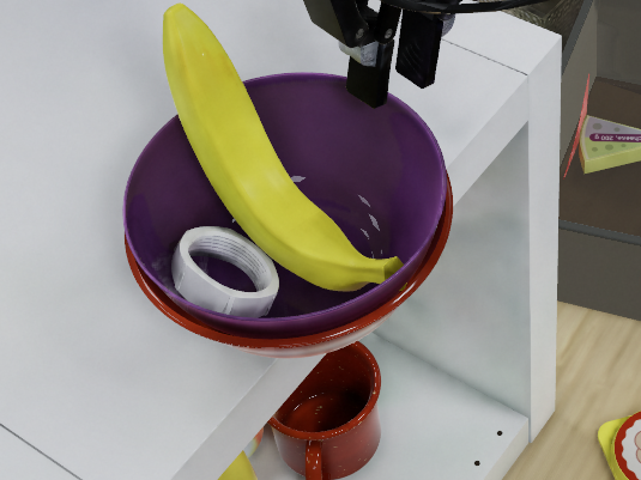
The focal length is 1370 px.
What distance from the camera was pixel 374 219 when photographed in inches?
28.05

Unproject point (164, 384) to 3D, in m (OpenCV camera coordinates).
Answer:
(-0.076, 0.071, 0.676)

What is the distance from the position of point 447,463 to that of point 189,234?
440mm

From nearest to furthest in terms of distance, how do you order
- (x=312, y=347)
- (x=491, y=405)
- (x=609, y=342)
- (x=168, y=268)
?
(x=312, y=347) → (x=168, y=268) → (x=491, y=405) → (x=609, y=342)

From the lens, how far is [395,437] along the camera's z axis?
1.070 meters

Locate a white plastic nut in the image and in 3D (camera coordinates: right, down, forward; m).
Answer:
(194, 286), at (-0.060, 0.022, 0.659)

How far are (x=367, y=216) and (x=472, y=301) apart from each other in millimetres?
298

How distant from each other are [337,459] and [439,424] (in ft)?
0.311

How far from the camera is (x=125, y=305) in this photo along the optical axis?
0.709m

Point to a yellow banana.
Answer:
(222, 122)

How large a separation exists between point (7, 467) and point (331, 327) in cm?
17.1

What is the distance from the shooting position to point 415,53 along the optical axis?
0.677 metres

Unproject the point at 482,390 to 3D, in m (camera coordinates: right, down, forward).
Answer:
(0.128, 0.120, 1.084)

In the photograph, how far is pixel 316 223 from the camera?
2.216 ft

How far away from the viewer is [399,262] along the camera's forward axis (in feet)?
2.090

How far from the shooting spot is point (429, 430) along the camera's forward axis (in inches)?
42.13

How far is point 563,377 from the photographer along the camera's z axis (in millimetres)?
1131

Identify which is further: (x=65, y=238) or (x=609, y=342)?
(x=609, y=342)
